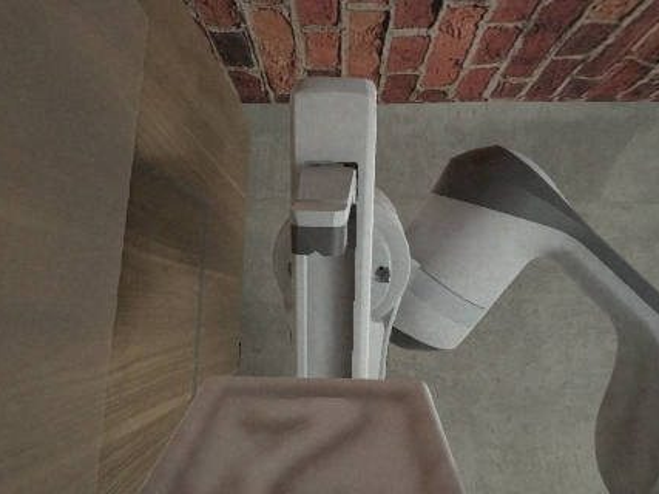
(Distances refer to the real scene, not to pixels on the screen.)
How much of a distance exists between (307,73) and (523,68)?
38.0 cm

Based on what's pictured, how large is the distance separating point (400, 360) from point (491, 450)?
0.23 meters

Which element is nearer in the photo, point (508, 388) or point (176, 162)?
point (176, 162)

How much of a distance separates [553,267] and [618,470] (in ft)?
1.90

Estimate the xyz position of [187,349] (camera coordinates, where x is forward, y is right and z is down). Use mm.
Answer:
(552, -191, 138)

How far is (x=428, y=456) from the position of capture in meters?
0.07

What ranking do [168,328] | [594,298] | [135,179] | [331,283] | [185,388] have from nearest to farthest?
[331,283] → [594,298] → [135,179] → [168,328] → [185,388]

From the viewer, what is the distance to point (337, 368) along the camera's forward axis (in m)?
0.20

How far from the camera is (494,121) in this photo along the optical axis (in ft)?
2.83

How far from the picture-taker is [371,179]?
16.9 cm

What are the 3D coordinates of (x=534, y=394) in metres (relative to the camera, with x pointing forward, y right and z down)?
(0.772, 0.397, 0.285)

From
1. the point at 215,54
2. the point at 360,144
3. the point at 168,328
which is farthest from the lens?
the point at 215,54

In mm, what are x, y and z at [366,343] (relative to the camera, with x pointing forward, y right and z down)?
(190, 17, 45)

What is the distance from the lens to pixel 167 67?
48.4 cm

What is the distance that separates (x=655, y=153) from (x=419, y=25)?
0.62m

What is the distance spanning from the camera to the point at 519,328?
2.601ft

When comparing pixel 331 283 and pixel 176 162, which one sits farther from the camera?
pixel 176 162

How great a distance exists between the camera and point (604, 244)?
28.4 cm

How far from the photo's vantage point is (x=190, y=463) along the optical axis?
0.233ft

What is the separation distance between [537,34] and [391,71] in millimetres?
231

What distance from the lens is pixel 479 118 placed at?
866 millimetres

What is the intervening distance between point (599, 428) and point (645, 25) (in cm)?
60.1

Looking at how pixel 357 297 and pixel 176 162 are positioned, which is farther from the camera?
pixel 176 162
